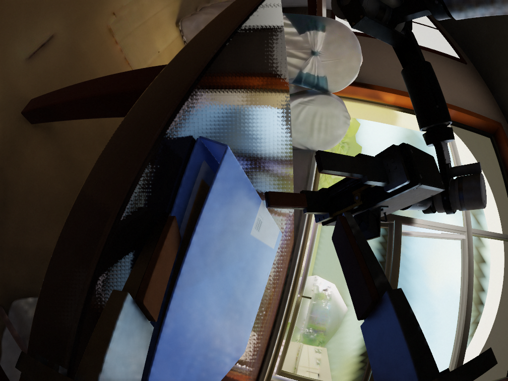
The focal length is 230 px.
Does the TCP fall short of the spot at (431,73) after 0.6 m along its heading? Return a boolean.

false

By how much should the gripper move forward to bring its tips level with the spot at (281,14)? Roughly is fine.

about 0.26 m

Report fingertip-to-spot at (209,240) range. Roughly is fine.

about 0.03 m

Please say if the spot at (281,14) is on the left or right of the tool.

right

